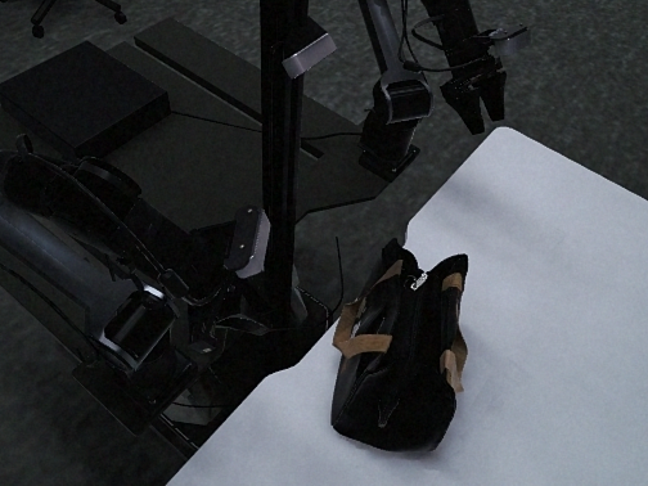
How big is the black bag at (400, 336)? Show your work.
True size ~ 28.6 cm
Endpoints: (389, 450), (410, 250)
Size in pixels = sqrt((410 - 389)**2 + (450 - 250)**2) = 201 px
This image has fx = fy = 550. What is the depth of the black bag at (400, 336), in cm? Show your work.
Depth = focal length * true size / size in pixels = 550 * 28.6 / 201 = 78.3 cm
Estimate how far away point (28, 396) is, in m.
1.535
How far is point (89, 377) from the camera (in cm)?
81.7
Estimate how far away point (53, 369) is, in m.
1.587
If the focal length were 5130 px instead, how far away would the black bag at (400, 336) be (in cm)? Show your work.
Depth = focal length * true size / size in pixels = 5130 * 28.6 / 201 = 729.9 cm
